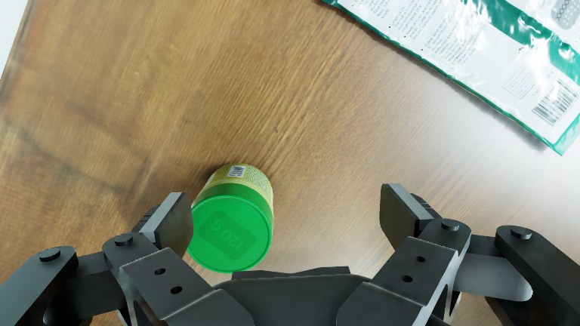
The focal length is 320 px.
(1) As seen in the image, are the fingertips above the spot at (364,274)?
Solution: Yes
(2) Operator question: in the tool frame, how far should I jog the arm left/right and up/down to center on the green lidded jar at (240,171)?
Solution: Left 37mm, down 30mm
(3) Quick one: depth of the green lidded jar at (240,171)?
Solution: Roughly 283mm
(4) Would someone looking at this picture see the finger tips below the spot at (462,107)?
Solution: Yes
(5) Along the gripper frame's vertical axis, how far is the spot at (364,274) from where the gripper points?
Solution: Down 161mm
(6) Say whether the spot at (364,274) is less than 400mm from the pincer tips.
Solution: Yes
